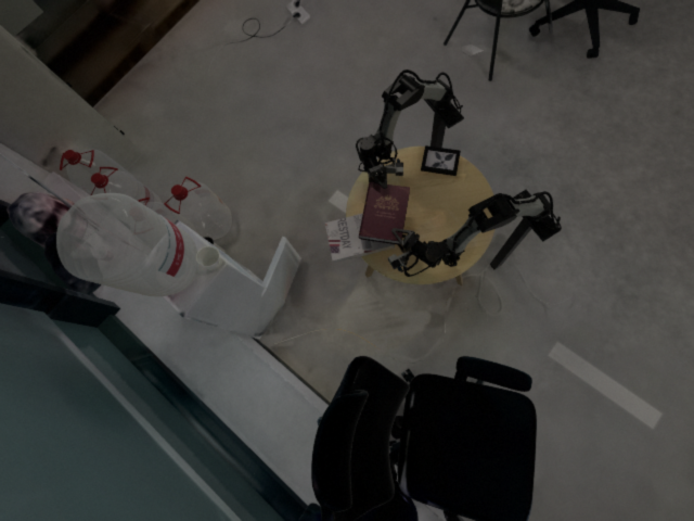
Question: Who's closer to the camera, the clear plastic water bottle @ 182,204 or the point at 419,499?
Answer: the point at 419,499

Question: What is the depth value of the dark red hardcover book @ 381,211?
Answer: 1.56 m

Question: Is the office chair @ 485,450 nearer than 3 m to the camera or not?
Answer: yes

